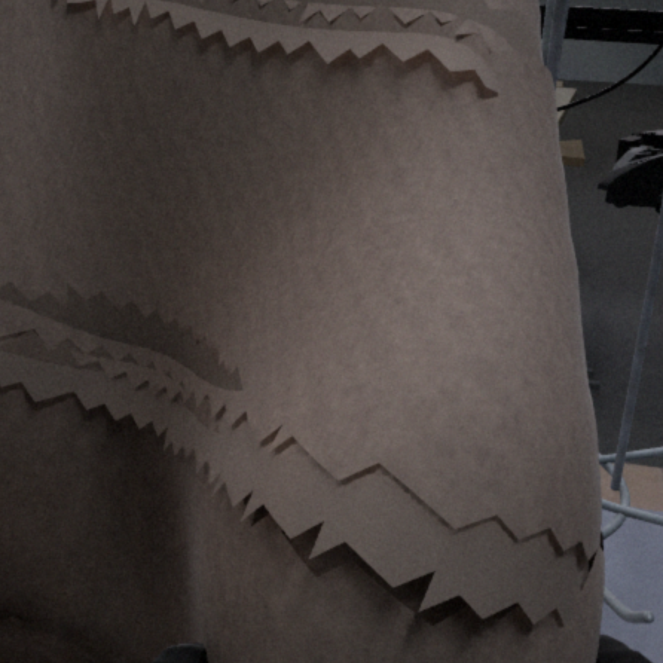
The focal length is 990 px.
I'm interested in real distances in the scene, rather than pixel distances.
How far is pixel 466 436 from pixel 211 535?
38mm

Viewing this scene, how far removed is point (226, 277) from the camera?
5.57 inches

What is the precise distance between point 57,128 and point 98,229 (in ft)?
0.06

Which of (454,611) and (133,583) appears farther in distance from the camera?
(133,583)

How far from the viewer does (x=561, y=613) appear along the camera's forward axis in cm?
9.4

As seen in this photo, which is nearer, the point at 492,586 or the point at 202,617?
the point at 492,586

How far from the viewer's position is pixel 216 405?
0.13 m

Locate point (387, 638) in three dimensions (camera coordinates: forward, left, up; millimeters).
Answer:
(90, -5, -27)

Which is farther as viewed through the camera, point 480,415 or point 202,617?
point 202,617

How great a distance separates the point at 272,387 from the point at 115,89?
0.07 metres

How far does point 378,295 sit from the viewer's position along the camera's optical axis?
0.355ft

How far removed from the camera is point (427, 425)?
0.304 ft

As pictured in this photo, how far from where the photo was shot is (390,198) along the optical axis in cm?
11.9

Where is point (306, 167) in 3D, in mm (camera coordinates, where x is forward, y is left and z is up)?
(136, 3, 23)

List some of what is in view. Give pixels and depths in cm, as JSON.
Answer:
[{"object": "wire hook stand", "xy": [558, 6], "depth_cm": 27.8}]

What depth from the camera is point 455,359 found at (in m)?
0.10

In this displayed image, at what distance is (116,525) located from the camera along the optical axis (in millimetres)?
160

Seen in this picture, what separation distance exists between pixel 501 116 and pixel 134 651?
0.10 m
